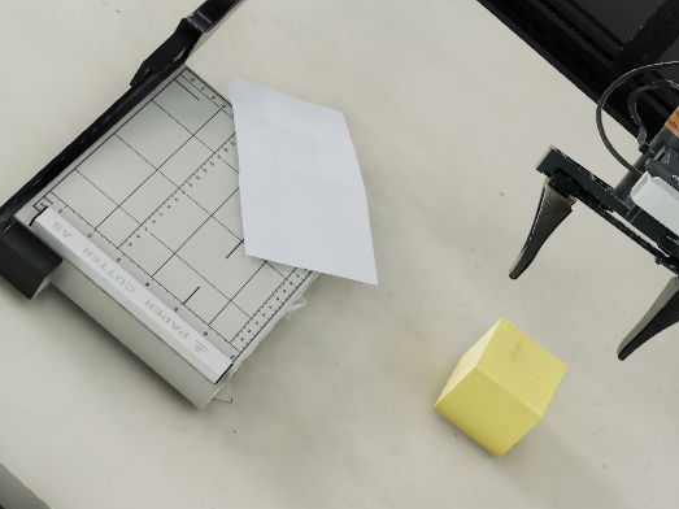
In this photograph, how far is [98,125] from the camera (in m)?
1.357

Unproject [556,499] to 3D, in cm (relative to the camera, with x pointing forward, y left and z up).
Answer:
(142.2, -15.6, -17.6)

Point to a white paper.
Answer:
(283, 173)

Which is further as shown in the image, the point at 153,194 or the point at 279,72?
the point at 279,72

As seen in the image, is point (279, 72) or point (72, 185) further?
point (279, 72)

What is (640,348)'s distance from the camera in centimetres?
155.9

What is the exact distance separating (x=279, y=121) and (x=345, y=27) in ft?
0.610

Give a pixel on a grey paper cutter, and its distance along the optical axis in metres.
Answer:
(172, 186), 1.368 metres

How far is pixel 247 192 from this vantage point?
139.3 centimetres

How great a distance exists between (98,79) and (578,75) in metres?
0.532

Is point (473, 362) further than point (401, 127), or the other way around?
point (401, 127)

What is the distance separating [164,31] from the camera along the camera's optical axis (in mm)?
1506

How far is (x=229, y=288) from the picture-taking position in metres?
1.339

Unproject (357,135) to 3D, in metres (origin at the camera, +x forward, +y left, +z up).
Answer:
(1.544, -0.014, 0.094)

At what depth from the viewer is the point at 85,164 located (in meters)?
1.342

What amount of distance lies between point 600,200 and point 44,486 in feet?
1.453

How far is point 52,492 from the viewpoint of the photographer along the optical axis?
1220 mm

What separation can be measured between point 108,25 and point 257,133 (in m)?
0.151

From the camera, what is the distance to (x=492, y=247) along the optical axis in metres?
1.544

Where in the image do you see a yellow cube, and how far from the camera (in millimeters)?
(509,366), 1390 millimeters
